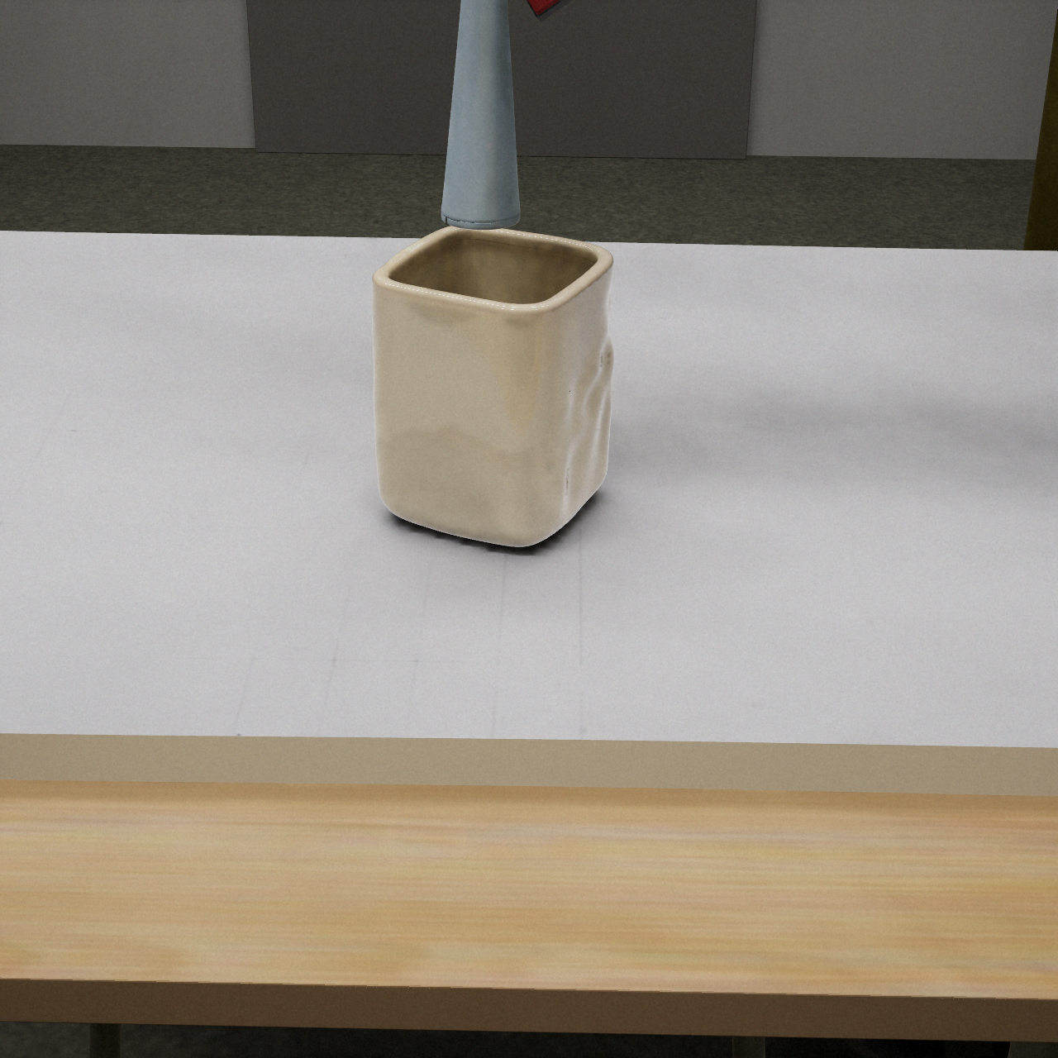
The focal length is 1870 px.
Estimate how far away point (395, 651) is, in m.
0.688
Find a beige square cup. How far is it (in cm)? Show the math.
Position in the image: (481, 374)
Edges: (373, 386), (612, 386)
Apparent size = 612 - 373 = 239 px
Real size: about 9.8 cm
Depth = focal length * real size / apparent size = 1870 * 9.8 / 239 = 76.7 cm
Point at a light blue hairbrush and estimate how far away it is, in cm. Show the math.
Position in the image: (483, 158)
Edges: (450, 114), (513, 114)
Apparent size = 513 - 450 = 63 px
Real size: about 2.4 cm
Depth = focal length * real size / apparent size = 1870 * 2.4 / 63 = 71.2 cm
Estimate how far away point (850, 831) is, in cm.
62.8
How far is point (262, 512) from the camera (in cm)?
78.3
